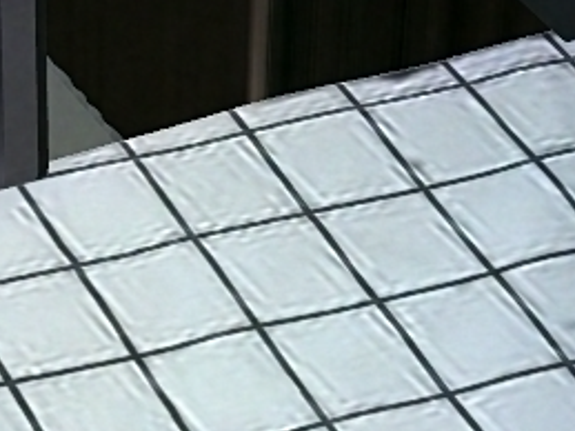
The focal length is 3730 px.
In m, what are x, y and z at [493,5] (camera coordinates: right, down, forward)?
(0.087, -0.089, 1.585)

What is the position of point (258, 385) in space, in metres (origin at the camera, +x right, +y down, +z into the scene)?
(-0.008, 0.046, 1.020)

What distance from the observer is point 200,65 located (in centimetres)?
197.6

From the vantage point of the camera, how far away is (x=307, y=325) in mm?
1043

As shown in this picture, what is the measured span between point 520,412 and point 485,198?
0.103 m

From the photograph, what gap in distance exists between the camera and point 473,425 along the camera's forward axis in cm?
100.7

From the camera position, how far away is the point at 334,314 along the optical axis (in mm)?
1048

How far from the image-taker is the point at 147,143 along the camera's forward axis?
1.118 metres

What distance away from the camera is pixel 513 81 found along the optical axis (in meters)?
1.152

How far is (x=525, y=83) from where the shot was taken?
1.151 meters

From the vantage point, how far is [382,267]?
1.068 metres

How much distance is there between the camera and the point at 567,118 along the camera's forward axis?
3.722ft

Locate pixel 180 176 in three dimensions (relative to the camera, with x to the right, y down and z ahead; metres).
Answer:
(-0.032, -0.012, 1.104)
